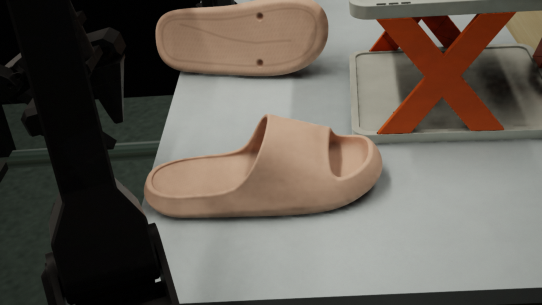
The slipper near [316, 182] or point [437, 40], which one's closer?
The slipper near [316, 182].
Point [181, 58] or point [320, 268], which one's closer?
Point [320, 268].
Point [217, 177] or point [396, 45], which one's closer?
Point [217, 177].
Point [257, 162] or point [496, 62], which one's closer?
Point [257, 162].
